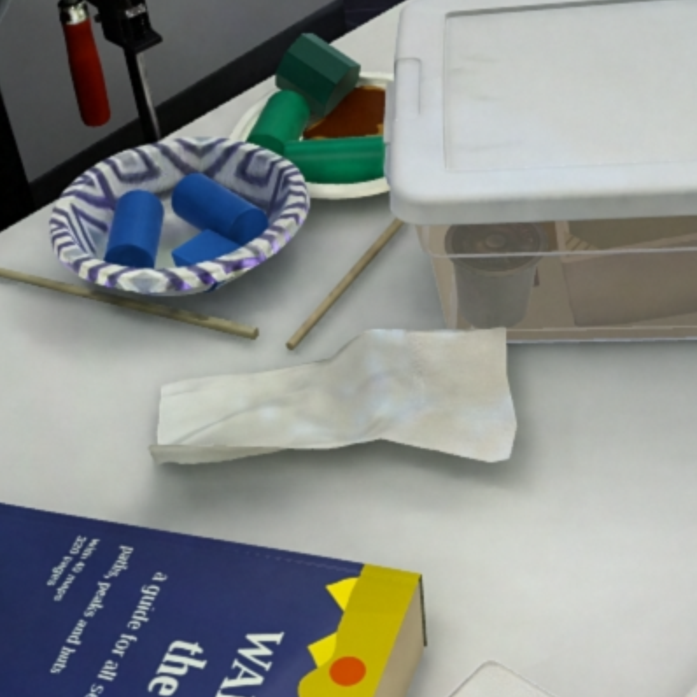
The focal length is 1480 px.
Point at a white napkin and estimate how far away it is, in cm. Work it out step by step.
Pixel: (324, 401)
Edge pixels: (161, 396), (511, 394)
Apparent span = sqrt((511 - 161)**2 + (396 - 394)**2) = 350 px
Physical span ~ 18.1 cm
Depth = focal length * physical span / apparent span = 1480 * 18.1 / 350 = 76.5 cm
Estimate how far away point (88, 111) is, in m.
1.05
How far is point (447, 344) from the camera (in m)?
0.73
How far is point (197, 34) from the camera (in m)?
2.37
